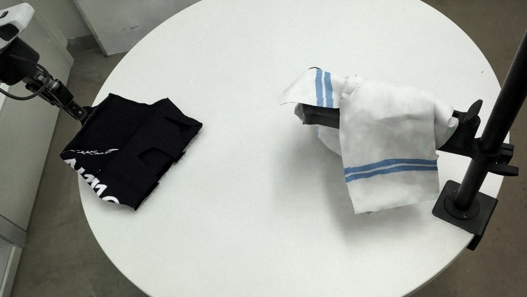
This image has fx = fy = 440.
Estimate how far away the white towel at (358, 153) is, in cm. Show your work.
Actual size ≈ 17.4 cm
Opposite edges: (349, 194), (375, 79)
Size in pixels = sqrt((375 - 349)^2 + (194 - 79)^2) = 118 px
Distance from the camera = focal length * actual size / size in pixels = 440 * 17.4 / 118 = 64.9 cm
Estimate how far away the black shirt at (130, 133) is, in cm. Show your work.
Actual size ≈ 20.6 cm
Opposite edges: (91, 186), (153, 103)
Size in pixels = sqrt((153 - 91)^2 + (186 - 103)^2) = 104 px
Distance from the camera = focal length * actual size / size in pixels = 440 * 20.6 / 104 = 87.2 cm
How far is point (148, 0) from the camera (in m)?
2.00
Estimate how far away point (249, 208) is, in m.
0.82
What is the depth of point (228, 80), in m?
1.01
